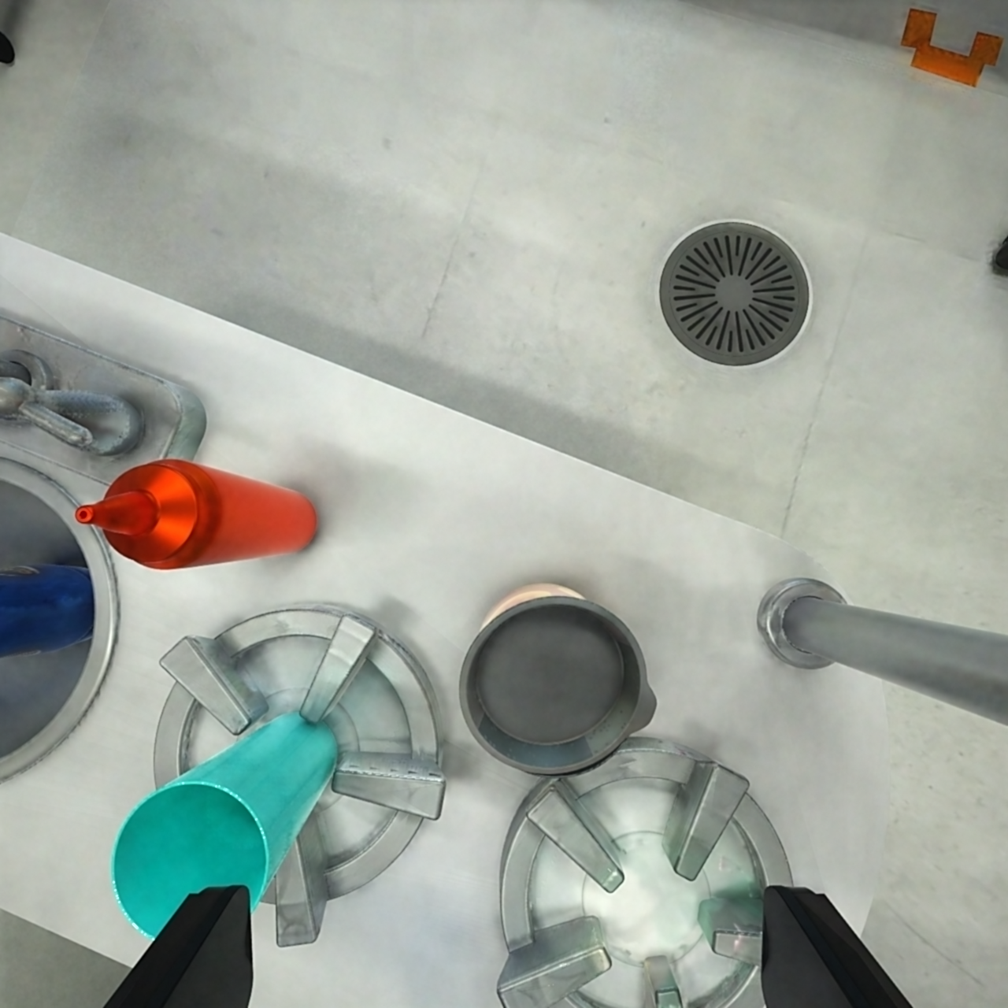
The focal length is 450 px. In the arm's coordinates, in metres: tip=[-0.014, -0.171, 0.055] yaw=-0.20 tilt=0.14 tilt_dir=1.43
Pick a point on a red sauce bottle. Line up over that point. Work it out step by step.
Red sauce bottle: at (164, 494)
Spot straight below the gripper: (507, 702)
Error right in the image ~ -0.102 m
Error up in the image ~ 0.073 m
Image right, in the arm's axes = (cos(yaw), sin(yaw)) = (cos(-0.20), sin(-0.20)) = (0.980, -0.199)
Image up, in the arm's axes = (-sin(yaw), cos(yaw)) = (0.199, 0.980)
Move = error right * image right + error up * image up = -0.102 * (0.980, -0.199) + 0.073 * (0.199, 0.980) = (-0.085, 0.092) m
New position = tip + move = (-0.014, -0.171) + (-0.085, 0.092) = (-0.099, -0.079) m
Distance to move = sqrt((-0.085)**2 + 0.092**2) = 0.125 m
Lined up to begin with (within 0.02 m)? 0.125 >= 0.02, so no
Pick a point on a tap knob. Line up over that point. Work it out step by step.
Tap knob: at (90, 421)
Spot straight below the gripper: (507, 702)
Error right in the image ~ -0.174 m
Error up in the image ~ 0.109 m
Image right, in the arm's axes = (cos(yaw), sin(yaw)) = (cos(-0.20), sin(-0.20)) = (0.980, -0.199)
Image up, in the arm's axes = (-sin(yaw), cos(yaw)) = (0.199, 0.980)
Move = error right * image right + error up * image up = -0.174 * (0.980, -0.199) + 0.109 * (0.199, 0.980) = (-0.149, 0.141) m
New position = tip + move = (-0.014, -0.171) + (-0.149, 0.141) = (-0.163, -0.030) m
Distance to move = sqrt((-0.149)**2 + 0.141**2) = 0.205 m
Lined up to begin with (within 0.02 m)? 0.205 >= 0.02, so no
